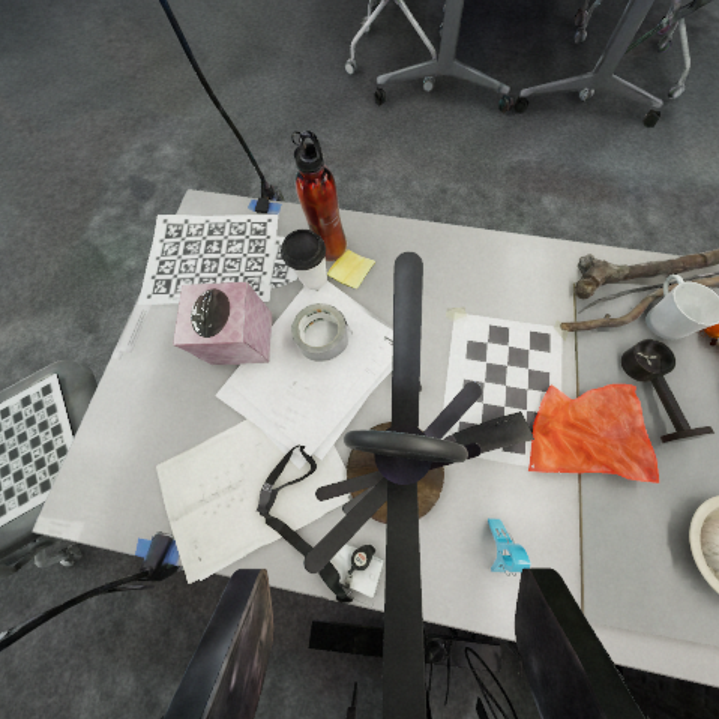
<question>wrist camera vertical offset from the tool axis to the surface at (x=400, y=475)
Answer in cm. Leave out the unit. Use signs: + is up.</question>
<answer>0.9</answer>
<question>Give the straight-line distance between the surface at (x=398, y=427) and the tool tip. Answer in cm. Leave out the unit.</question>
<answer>4.6</answer>
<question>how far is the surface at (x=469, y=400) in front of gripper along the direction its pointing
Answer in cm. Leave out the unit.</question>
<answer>14.1</answer>
